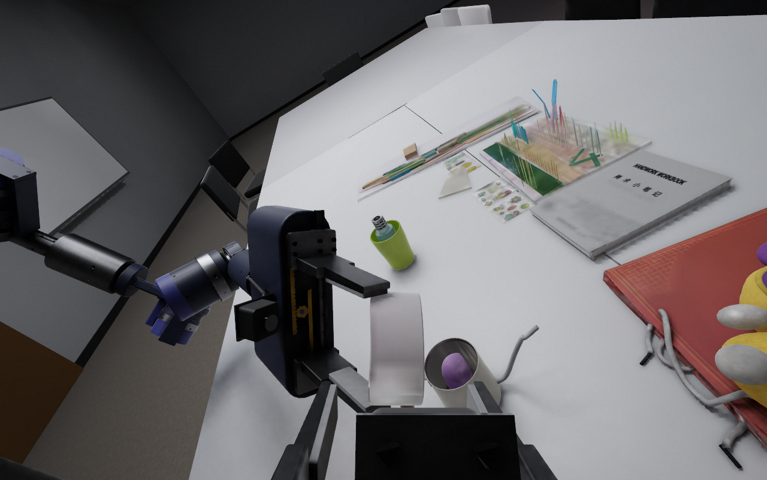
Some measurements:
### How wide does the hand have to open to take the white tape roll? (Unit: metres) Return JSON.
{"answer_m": 0.028}

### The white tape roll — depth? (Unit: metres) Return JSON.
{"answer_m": 0.178}

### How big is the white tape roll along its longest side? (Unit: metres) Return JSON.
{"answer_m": 0.062}

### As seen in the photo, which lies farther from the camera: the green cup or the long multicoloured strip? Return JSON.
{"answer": "long multicoloured strip"}

